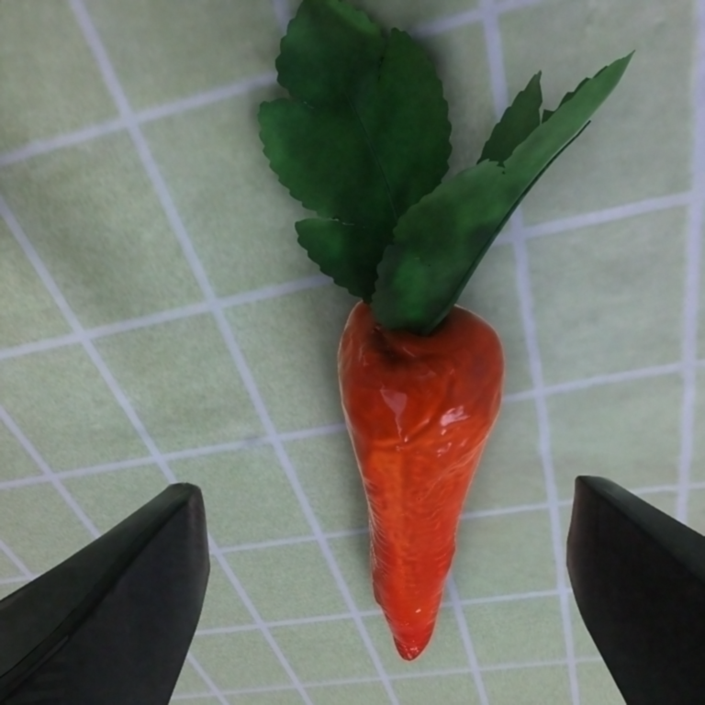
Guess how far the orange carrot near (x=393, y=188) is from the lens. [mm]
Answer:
roughly 123 millimetres
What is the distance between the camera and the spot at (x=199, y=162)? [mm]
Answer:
roughly 131 millimetres
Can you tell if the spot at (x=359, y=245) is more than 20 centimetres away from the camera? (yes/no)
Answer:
no
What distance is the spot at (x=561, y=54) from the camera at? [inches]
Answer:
roughly 4.5 inches
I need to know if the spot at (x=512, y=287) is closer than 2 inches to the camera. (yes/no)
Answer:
no
